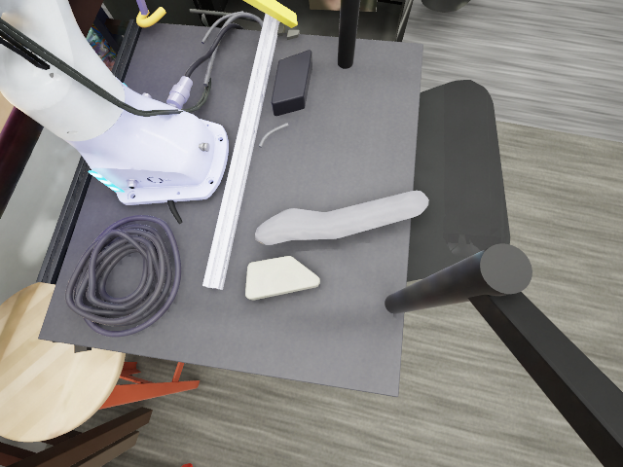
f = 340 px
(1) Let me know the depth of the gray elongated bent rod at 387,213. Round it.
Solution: ~51 centimeters
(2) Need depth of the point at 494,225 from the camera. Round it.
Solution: ~55 centimeters
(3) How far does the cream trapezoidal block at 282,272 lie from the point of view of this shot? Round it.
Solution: ~51 centimeters
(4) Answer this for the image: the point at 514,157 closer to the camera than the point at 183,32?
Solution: no
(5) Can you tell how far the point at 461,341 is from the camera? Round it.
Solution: ~137 centimeters
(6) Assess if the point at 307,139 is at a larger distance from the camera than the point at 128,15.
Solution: no
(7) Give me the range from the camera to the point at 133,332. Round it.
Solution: ~51 centimeters
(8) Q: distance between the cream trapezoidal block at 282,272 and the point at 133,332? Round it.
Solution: ~24 centimeters
